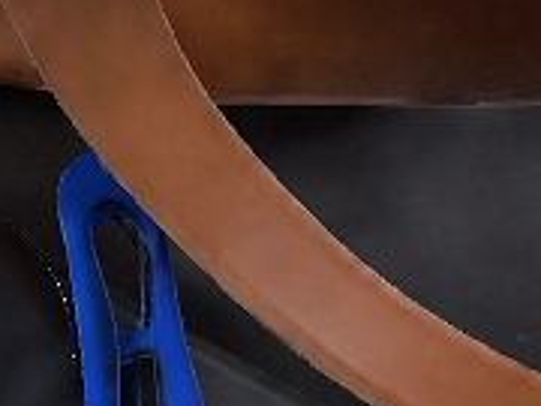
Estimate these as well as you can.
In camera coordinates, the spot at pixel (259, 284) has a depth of 7.7 inches.
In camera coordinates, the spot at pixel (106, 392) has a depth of 7.6 inches.
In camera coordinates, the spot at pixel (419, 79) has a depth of 9.2 inches.
